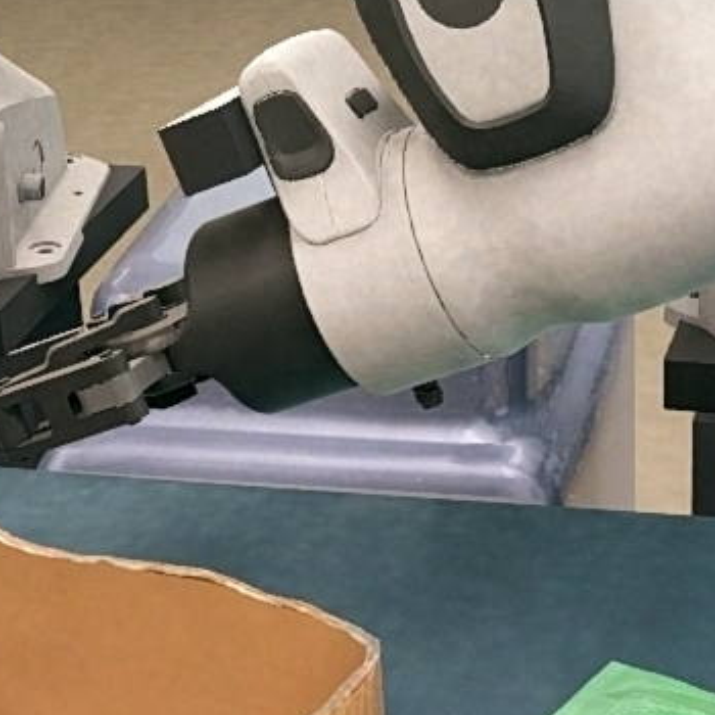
depth reading for the point at column 550, row 303: 0.83 m.
depth reading for the point at column 70, row 683: 0.73 m.
depth reading for the point at column 182, row 397: 0.90 m.
depth reading for the point at column 601, row 19: 0.79 m.
